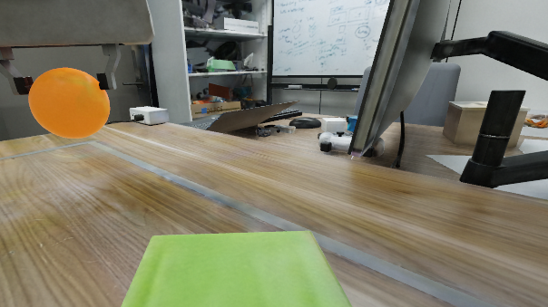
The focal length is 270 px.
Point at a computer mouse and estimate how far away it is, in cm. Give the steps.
Pixel: (302, 124)
Endpoints: (289, 122), (320, 122)
Size in the image = 320 - 289 = 31 px
True size: about 11.5 cm
Depth = focal length * true size / size in the image = 270 * 11.5 / 31 = 100.2 cm
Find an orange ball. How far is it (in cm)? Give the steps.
Pixel: (83, 106)
Endpoints: (68, 68), (68, 138)
Size in the image = 138 - 68 = 70 px
True size: about 7.4 cm
Depth = focal length * true size / size in the image = 270 * 7.4 / 70 = 28.5 cm
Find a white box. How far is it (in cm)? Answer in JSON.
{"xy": [155, 118], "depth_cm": 86.2}
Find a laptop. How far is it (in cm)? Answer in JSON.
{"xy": [230, 117], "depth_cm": 82.8}
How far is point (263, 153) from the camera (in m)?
0.55
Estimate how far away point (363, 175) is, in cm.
42.1
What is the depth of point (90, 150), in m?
0.61
